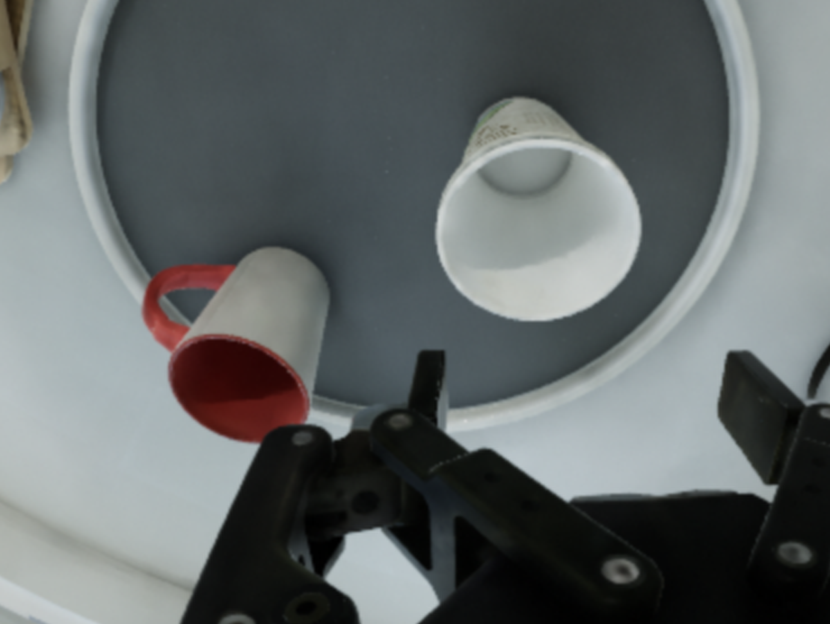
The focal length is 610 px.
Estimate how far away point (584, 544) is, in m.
0.078
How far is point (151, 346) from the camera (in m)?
0.481
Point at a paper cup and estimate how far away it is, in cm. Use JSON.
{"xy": [573, 223], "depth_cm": 32.1}
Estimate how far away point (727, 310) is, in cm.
46.3
